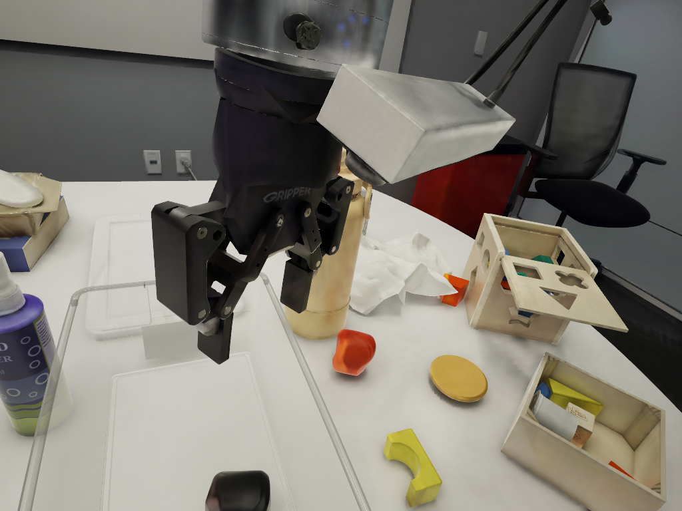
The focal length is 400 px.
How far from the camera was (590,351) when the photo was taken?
623 mm

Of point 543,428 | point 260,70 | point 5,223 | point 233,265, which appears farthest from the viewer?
point 5,223

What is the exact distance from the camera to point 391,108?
11.9 centimetres

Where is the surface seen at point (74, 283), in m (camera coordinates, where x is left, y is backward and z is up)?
(0.395, -0.589, -0.042)

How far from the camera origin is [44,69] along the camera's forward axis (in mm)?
1512

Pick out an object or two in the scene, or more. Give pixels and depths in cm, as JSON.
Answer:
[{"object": "chair", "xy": [580, 209], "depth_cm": 180.6}, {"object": "cardboard box", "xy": [30, 220], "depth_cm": 59.2}]

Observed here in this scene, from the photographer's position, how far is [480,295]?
1.987 feet

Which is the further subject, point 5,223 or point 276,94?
point 5,223

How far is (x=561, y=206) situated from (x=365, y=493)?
5.949 feet

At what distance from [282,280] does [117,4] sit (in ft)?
4.82

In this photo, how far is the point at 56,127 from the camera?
1621 millimetres

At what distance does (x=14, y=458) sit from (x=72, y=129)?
1.67 meters

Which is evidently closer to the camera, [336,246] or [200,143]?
[336,246]

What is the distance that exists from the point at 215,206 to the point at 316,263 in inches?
4.00

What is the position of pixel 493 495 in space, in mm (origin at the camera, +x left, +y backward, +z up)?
(-155, -402, -243)

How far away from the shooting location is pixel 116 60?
62.45 inches

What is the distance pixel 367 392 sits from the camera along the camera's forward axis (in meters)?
0.49

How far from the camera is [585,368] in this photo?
0.59 meters
